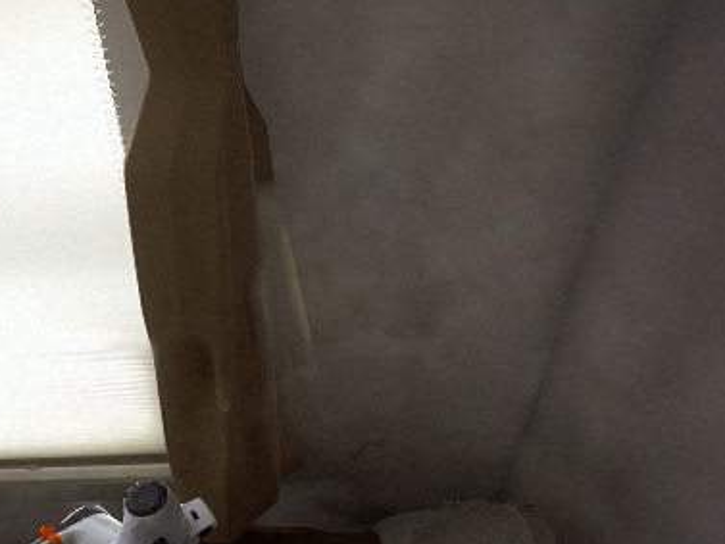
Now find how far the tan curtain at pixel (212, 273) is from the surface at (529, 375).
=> ~95.6 cm.
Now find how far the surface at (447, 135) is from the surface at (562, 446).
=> ~81.5 cm.
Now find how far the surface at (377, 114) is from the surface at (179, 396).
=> ~64.9 cm.
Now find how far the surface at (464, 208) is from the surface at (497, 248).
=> ~13.3 cm.
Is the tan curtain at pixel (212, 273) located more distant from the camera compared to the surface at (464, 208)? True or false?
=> False.
